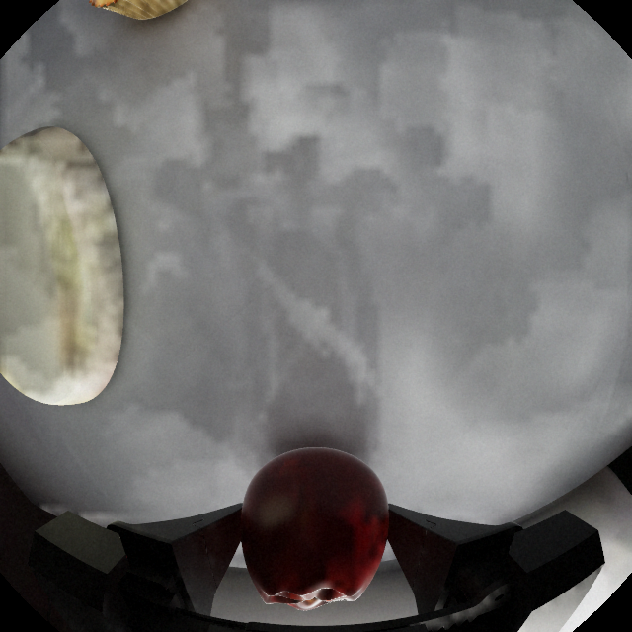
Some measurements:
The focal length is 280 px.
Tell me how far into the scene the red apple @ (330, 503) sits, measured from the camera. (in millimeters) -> I'd estimate 92 millimeters.
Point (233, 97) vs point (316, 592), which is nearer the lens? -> That's point (316, 592).
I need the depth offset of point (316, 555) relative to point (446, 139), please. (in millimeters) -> Approximately -23 millimeters.
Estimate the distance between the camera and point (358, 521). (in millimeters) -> Approximately 90 millimeters.
